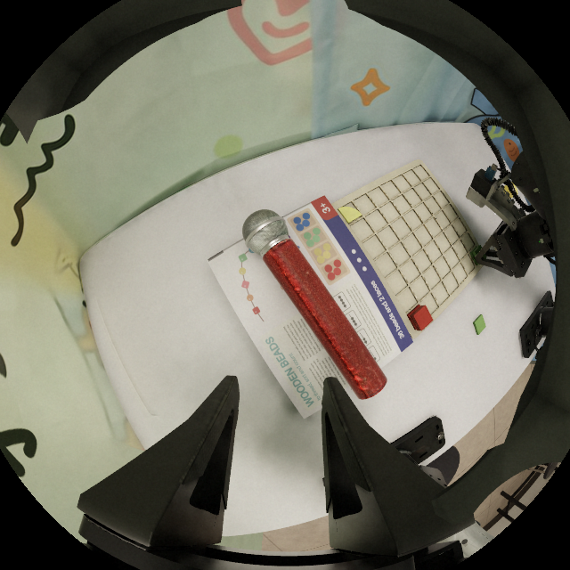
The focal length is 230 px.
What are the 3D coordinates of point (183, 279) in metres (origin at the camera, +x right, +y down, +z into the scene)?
(-0.134, -0.008, 0.280)

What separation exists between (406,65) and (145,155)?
365 millimetres

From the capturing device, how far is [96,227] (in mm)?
269

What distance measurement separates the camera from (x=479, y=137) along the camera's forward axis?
33.4cm

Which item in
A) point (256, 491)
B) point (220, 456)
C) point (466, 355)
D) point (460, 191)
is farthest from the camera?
point (460, 191)

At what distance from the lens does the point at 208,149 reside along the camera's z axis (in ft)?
0.863

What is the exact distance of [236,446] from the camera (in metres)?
0.252

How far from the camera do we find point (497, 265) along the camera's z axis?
9.03 inches

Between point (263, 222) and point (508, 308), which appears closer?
point (263, 222)

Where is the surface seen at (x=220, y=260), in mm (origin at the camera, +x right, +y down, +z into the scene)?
(-73, -28, 250)

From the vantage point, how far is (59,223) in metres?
0.201

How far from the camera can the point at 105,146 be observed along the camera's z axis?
0.153m

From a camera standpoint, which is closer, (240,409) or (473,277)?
(240,409)

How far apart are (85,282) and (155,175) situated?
0.220 meters

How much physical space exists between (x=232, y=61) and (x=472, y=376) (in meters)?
0.557

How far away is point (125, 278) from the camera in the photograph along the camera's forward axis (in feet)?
0.915

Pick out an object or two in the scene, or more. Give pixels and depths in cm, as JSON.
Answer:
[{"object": "red handheld microphone", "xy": [329, 320], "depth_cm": 20.6}]

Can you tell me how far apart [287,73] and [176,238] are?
0.866 feet
